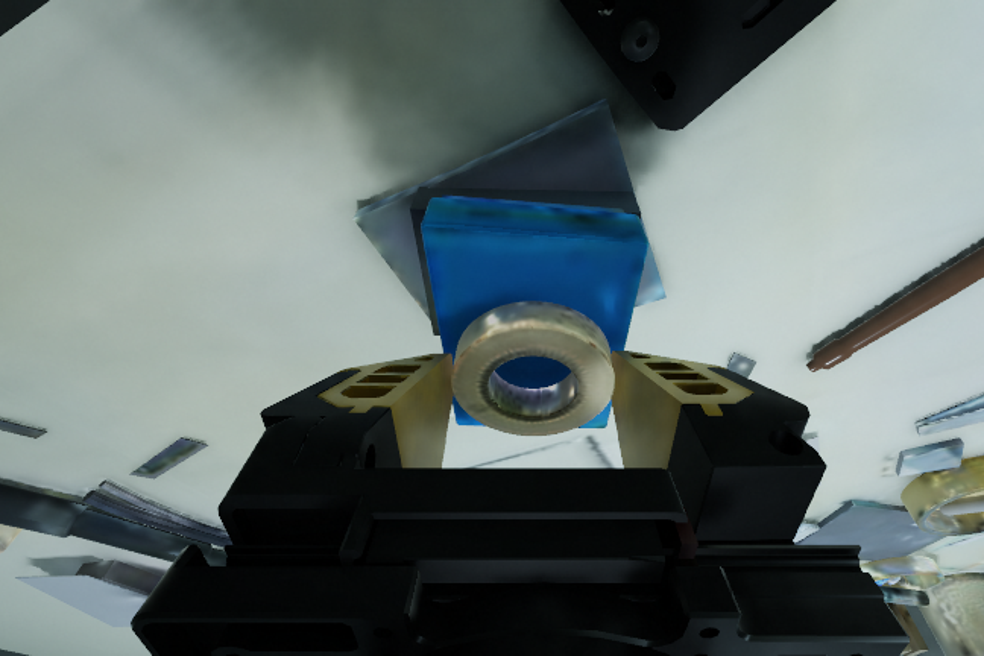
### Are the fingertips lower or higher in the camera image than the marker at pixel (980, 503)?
higher

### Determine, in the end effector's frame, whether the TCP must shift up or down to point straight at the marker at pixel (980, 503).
down

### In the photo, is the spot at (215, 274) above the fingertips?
yep

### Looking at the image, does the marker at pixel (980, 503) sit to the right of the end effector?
yep

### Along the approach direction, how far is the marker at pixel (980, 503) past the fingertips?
10.5cm

